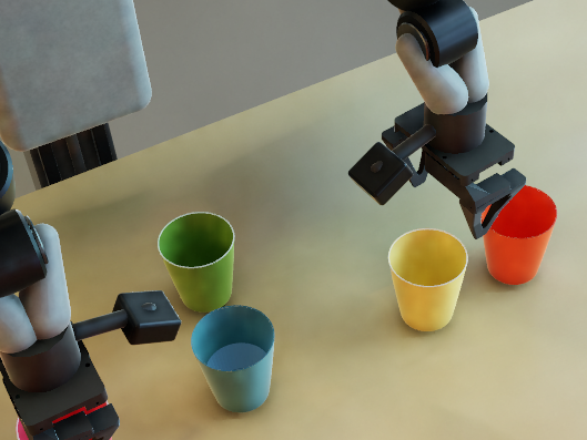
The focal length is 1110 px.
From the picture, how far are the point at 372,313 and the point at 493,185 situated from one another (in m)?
0.22

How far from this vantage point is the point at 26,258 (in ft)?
2.63

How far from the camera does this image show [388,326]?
1.14 meters

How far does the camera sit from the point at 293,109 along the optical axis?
1389mm

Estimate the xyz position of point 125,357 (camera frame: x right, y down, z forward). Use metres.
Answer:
(-0.170, 0.140, 1.135)

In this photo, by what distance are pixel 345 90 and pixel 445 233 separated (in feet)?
1.18

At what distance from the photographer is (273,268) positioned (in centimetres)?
120.5

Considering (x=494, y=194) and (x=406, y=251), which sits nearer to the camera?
(x=494, y=194)

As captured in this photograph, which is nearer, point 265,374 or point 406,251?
point 265,374

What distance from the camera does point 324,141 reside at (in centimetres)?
134.3

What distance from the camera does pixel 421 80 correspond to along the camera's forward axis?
3.158 ft

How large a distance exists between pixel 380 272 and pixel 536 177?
0.23 m

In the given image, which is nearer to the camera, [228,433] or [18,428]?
[18,428]

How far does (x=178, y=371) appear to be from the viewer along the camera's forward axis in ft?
3.67

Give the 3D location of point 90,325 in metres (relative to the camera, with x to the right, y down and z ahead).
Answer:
(-0.158, 0.082, 0.870)

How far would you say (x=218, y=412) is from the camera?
107.9 cm

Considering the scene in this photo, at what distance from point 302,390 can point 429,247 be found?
194mm
